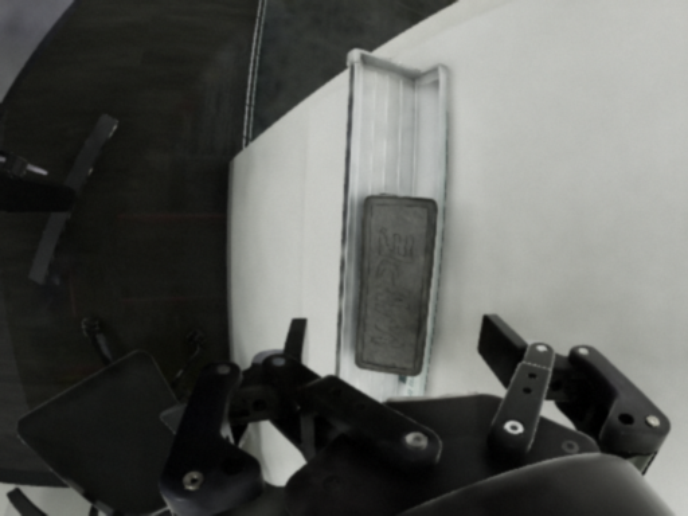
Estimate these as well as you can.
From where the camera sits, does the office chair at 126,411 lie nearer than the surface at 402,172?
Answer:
No.
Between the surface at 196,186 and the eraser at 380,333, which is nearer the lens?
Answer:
The eraser at 380,333.
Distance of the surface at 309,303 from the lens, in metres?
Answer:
0.476 metres.
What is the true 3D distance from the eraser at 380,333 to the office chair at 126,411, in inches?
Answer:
33.6 inches.
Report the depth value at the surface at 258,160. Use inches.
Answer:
32.1 inches.
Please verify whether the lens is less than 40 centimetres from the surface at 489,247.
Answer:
Yes.
